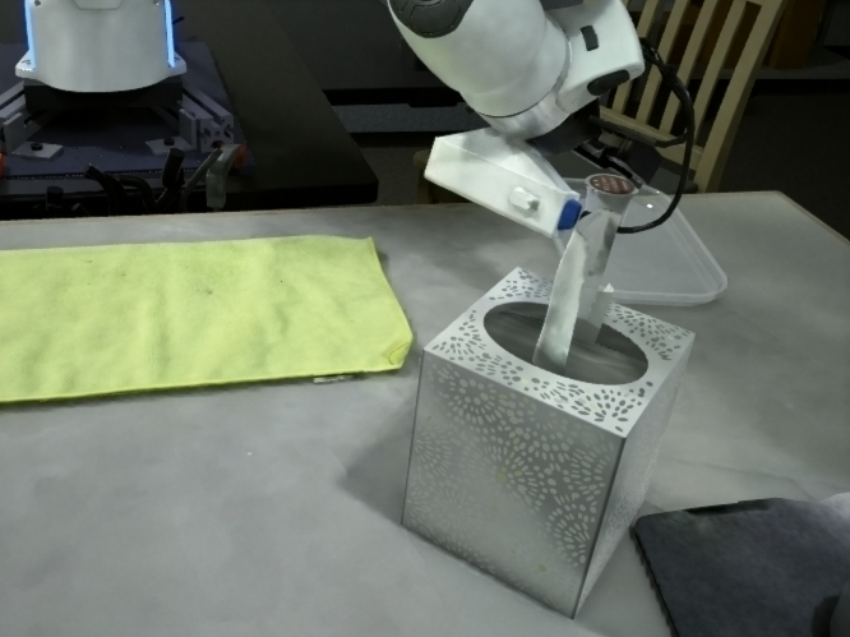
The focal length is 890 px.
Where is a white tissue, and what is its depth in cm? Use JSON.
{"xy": [574, 285], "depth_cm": 43.6}
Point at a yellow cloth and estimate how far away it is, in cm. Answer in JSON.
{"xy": [273, 308], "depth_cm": 70.6}
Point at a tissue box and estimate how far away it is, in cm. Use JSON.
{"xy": [490, 433], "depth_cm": 45.7}
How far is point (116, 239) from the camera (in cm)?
79.7
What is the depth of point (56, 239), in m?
0.790
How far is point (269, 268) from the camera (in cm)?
75.2
